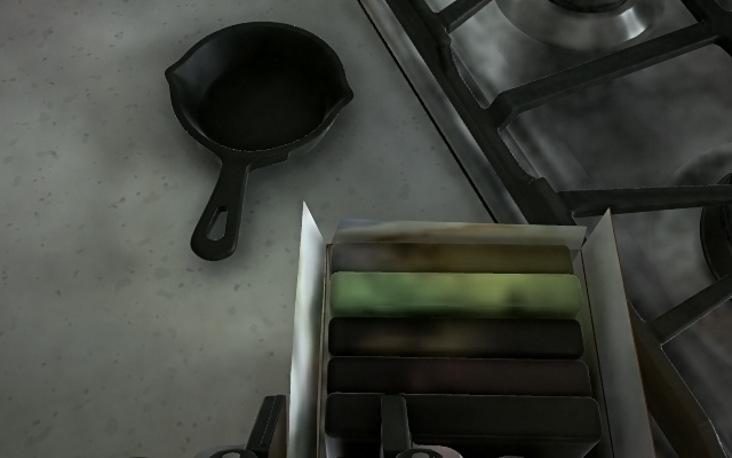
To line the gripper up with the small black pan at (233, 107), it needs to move 6 centimetres to the left.
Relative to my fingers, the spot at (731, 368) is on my right.
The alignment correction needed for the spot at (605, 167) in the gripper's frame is 15 centimetres to the right and 5 centimetres up.
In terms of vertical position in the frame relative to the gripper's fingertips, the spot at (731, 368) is further up.
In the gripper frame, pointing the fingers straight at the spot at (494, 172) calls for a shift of 8 centimetres to the right and 6 centimetres up.
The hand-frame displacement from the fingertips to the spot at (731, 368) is 19 centimetres to the right, 4 centimetres down and 16 centimetres forward.
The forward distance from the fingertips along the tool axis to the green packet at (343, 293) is 3 centimetres.
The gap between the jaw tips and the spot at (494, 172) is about 21 centimetres.
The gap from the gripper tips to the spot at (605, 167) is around 29 centimetres.
